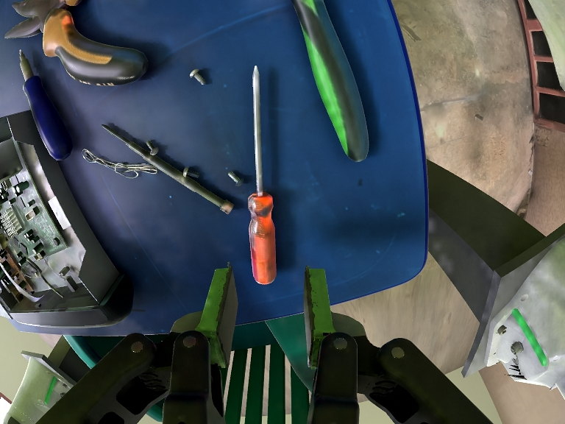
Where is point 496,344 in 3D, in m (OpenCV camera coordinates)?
(0.265, 0.163, 0.195)

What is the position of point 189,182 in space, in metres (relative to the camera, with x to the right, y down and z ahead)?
(-0.052, -0.017, 0.132)

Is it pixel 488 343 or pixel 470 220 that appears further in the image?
pixel 470 220

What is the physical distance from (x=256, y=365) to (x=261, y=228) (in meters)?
0.597

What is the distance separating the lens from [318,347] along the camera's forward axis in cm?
7.7

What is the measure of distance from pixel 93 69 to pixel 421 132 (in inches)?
7.42

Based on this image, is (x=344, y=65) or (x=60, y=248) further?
(x=60, y=248)

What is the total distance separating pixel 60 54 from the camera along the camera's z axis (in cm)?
8.4

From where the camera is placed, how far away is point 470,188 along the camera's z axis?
0.370 m

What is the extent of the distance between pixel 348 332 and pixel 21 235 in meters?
0.288

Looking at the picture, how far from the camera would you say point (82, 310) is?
13.5 cm

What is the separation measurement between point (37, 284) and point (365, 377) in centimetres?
34.4

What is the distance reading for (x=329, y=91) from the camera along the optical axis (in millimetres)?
106

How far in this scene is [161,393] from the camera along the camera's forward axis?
0.222ft

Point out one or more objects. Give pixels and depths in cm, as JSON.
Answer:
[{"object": "slender pointed rod", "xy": [142, 152], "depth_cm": 12.4}, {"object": "small orange handled screwdriver", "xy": [262, 232], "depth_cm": 13.6}, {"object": "blue handled screwdriver", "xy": [48, 134], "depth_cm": 10.2}]

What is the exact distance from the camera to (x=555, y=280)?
12.8cm

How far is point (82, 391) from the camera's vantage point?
0.043 metres

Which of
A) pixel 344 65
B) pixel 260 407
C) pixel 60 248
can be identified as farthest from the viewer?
pixel 260 407
